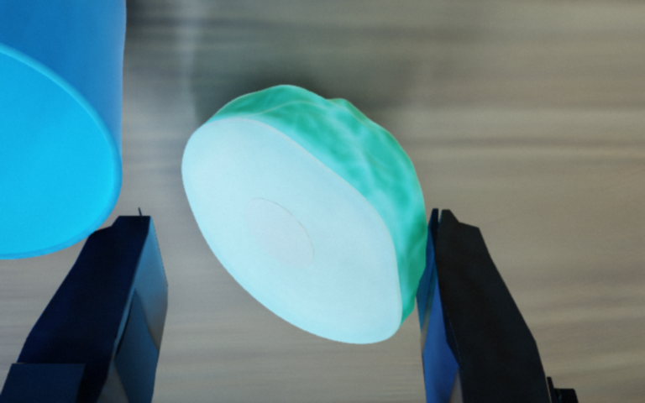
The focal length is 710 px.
Based on this photo, what's the distance between point (437, 18) and the halved toy vegetable seen at (273, 220)? (Unit: m) roughly 0.055 m
Where along the depth axis is the halved toy vegetable seen at (273, 220), counting from the camera? (Unit: m) Approximately 0.142 m.
Quick one: depth of point (365, 289)? (Unit: m) It's about 0.137 m away.
